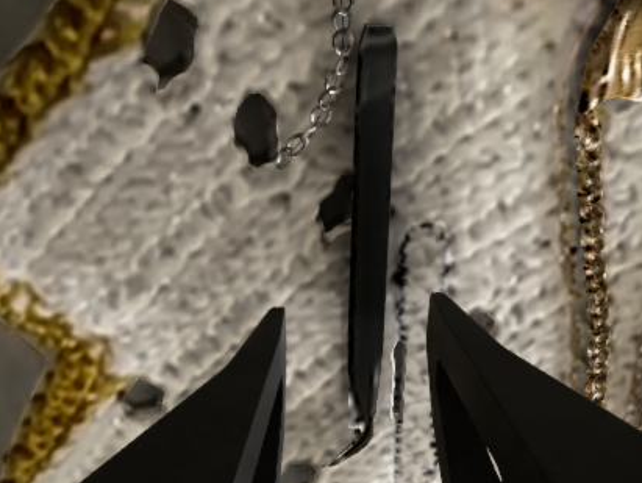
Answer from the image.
From the camera's point of view, how much farther is pixel (192, 271) than the black tweezers located at (381, 80), in meters? Reply in plain English.
Measured from the camera, pixel (192, 271) sits behind the black tweezers located at (381, 80) by 0.031 metres.
Pixel (580, 7) vs pixel (624, 375), which is nearer the lens? Reply in plain English.
Between pixel (580, 7) and pixel (624, 375), the one that comes first in depth is pixel (580, 7).
Estimate depth: the gold necklace located at (624, 66). (in meters) Reply in plain English.
The camera's distance to the gold necklace located at (624, 66) comes out to 0.155 metres.
depth from camera for the silver chain located at (303, 136)
(in meters) Reply in plain English.
The distance from the camera to the silver chain located at (303, 136) is 0.168 metres.
Compute the depth of pixel (389, 157) in camera coordinates. (in meters) Reply in plain English.
The depth of pixel (389, 157) is 0.170 metres.
Estimate the distance from the camera to pixel (413, 480). (in meters) Reply in plain English.
Pixel (413, 480) sits 0.235 metres from the camera.
